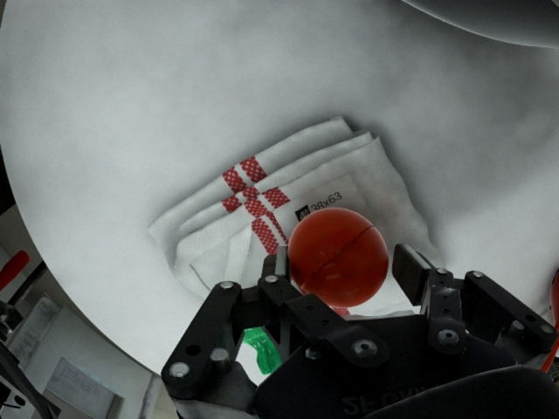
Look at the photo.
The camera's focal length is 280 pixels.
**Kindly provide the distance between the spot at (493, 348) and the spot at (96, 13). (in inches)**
10

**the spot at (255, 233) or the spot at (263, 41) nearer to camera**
spot at (263, 41)

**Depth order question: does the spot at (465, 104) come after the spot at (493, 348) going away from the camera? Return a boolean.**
true

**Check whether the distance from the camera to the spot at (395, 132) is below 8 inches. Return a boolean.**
true

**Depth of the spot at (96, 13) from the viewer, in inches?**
5

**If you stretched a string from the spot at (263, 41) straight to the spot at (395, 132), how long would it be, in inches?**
4

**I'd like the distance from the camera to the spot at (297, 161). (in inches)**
6

